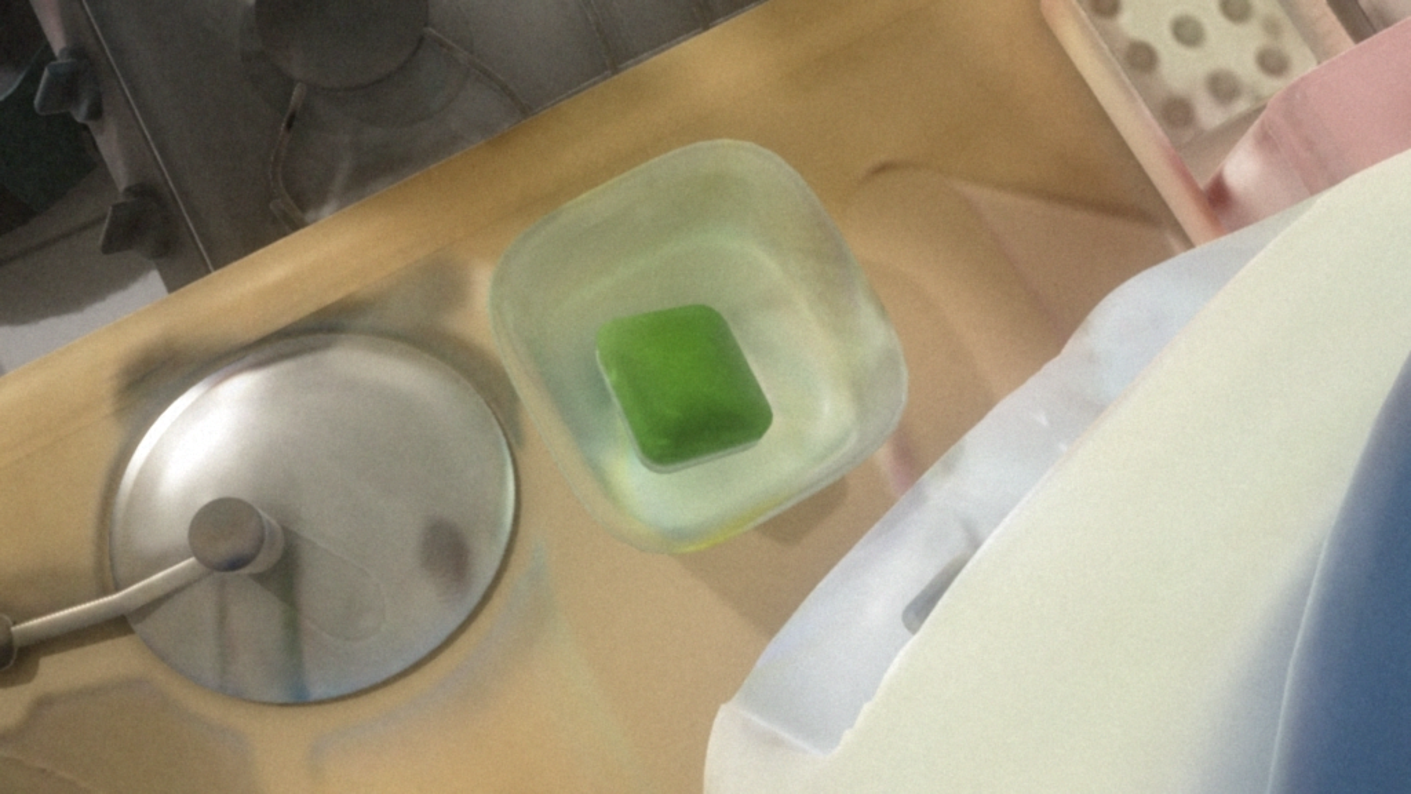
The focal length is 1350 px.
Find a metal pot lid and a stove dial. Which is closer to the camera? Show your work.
Metal pot lid: at (327, 546), depth: about 56.7 cm
Stove dial: at (131, 224), depth: about 68.5 cm
Depths: 56.7 < 68.5
Closer to the camera: metal pot lid
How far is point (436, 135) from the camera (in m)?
0.687
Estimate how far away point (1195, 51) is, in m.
0.628
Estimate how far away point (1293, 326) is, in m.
0.253
